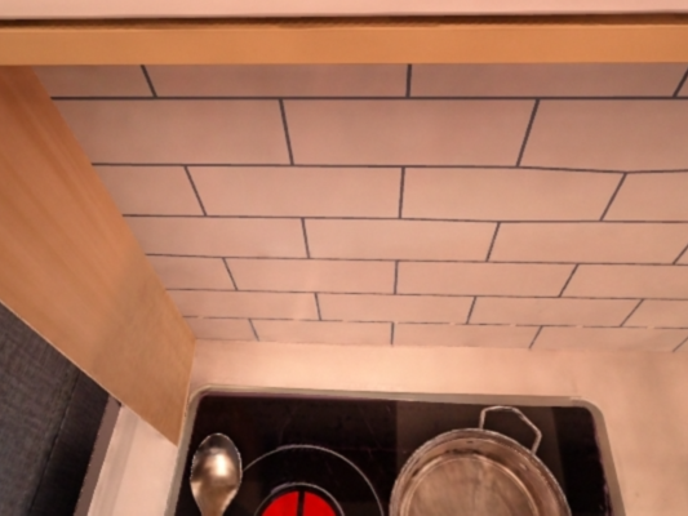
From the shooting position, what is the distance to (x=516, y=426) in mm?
345

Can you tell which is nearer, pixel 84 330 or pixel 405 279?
pixel 84 330

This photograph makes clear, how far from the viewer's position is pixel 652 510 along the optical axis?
317 millimetres

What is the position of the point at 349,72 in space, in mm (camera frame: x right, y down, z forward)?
(2, -68, 195)

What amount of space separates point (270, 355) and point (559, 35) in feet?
1.040

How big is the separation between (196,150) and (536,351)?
27.5cm

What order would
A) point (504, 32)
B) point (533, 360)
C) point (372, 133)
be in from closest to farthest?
point (504, 32) → point (372, 133) → point (533, 360)

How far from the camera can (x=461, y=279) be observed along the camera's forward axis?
30.8 cm

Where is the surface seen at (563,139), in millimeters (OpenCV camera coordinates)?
(90, -49, 216)

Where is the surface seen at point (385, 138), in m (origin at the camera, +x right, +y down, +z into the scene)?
(0.017, -0.050, 0.221)

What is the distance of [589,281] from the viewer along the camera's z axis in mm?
303

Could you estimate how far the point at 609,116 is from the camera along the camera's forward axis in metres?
0.205

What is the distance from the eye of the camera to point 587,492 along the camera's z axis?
1.053 feet

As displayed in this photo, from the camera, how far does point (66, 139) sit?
22.4cm

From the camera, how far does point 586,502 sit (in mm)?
318

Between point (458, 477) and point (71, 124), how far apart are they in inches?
11.33

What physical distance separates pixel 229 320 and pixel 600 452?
0.258 m

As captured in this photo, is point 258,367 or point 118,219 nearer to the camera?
point 118,219

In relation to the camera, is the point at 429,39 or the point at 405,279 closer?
the point at 429,39

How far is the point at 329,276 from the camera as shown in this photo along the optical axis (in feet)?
1.030

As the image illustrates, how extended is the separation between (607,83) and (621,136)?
30 mm

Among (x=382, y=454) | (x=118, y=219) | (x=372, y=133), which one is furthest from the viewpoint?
(x=382, y=454)

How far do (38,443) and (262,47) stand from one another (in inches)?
16.07
